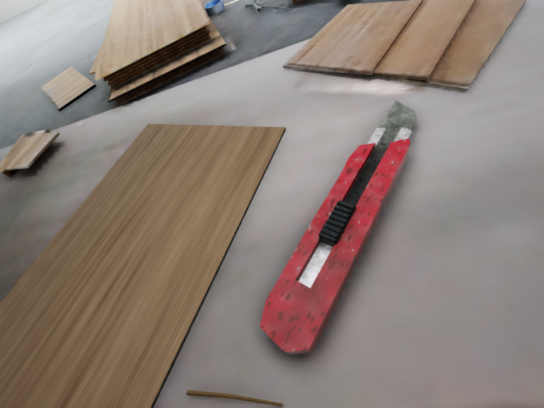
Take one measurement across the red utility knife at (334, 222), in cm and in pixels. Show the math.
Physical span: about 2.9 cm
Opposite edges: (316, 213), (367, 239)
Span in pixels = sqrt((367 - 316)^2 + (239 - 213)^2) = 57 px
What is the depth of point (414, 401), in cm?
9.5
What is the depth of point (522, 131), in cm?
14.3
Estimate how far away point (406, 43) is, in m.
0.210
